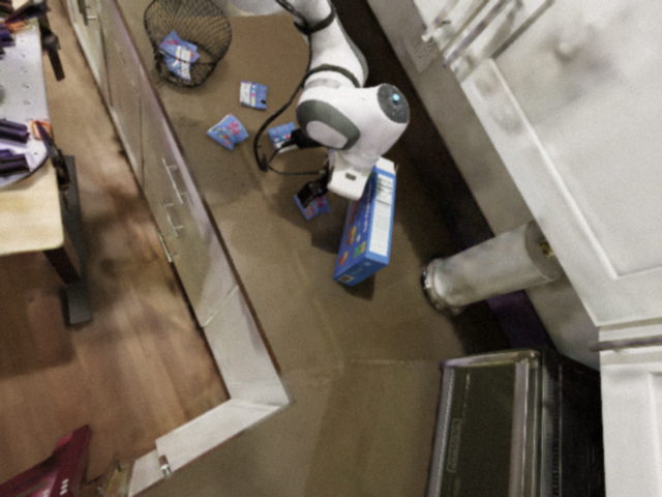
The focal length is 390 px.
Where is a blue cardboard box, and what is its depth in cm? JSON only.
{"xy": [371, 257], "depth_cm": 76.2}
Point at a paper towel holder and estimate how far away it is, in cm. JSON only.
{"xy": [458, 310], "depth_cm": 100.6}
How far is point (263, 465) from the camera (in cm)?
71.9
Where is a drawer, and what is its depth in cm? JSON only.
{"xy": [200, 303], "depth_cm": 135.4}
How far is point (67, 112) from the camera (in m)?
1.675
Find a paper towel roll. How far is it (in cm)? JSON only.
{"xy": [515, 267], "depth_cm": 77.2}
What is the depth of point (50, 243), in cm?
70.3
